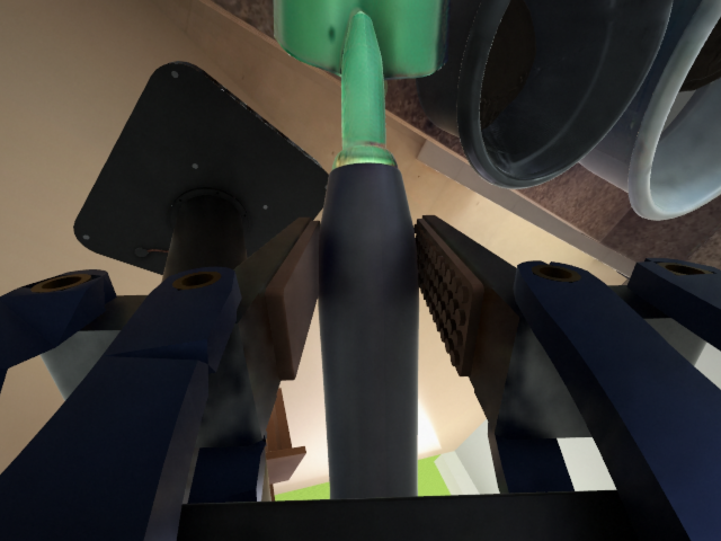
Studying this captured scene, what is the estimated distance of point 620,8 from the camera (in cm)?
25.6

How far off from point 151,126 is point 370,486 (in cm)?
83.2

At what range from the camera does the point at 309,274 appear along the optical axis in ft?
0.249

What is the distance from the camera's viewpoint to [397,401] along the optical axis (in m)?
0.086

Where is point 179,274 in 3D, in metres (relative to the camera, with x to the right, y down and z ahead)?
(-0.026, 0.001, 0.043)

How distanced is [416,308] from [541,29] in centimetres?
40.9

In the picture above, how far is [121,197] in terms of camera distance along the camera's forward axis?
716mm

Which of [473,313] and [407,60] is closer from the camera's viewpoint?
[473,313]

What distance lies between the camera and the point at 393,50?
0.319 feet

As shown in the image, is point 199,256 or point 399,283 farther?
point 199,256

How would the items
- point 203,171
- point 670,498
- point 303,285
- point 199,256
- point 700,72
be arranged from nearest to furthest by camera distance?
point 670,498 < point 303,285 < point 700,72 < point 199,256 < point 203,171

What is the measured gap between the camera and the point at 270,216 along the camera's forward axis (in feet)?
2.878

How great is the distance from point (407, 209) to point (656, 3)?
34.4 cm

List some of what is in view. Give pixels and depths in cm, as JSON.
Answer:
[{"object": "green hand trowel", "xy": [368, 426], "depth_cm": 8.5}]

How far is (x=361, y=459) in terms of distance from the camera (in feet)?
0.282

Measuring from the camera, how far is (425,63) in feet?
0.317

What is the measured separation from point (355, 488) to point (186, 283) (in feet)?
0.266

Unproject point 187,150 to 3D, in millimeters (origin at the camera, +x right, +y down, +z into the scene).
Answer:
(-412, -288, 709)
